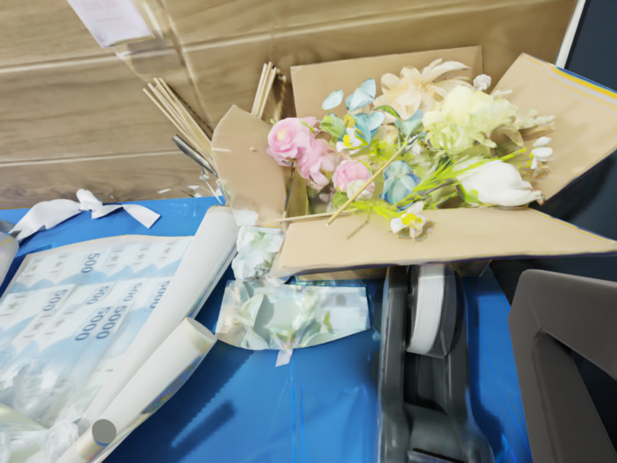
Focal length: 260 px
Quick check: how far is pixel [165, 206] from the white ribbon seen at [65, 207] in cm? 17.0
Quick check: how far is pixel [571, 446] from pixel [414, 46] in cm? 35.3
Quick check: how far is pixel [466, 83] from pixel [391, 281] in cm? 21.4
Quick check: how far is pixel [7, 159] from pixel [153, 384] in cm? 47.5
